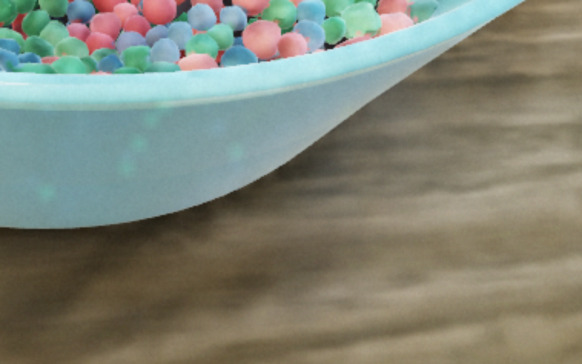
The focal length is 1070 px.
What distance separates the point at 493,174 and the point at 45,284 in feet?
0.269

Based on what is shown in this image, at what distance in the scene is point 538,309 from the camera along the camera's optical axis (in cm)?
17.7

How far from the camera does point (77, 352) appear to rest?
15.6 cm

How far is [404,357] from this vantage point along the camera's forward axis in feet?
0.546

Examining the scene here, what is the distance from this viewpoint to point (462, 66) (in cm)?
21.0

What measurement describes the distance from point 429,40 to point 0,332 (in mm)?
80

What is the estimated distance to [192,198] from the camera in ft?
0.515

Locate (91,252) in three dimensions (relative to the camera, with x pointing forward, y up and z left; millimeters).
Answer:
(167, -11, 31)

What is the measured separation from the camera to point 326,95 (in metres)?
0.118

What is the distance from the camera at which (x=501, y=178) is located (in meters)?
0.193

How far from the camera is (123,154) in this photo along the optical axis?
121mm

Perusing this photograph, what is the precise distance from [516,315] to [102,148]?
0.085 meters

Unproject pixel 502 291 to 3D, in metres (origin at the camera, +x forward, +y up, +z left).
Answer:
(0.178, -0.018, -0.035)

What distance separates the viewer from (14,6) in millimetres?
155

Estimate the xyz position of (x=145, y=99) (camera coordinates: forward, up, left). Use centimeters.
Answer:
(10.1, 0.8, 1.4)

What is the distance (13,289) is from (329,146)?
0.061 meters
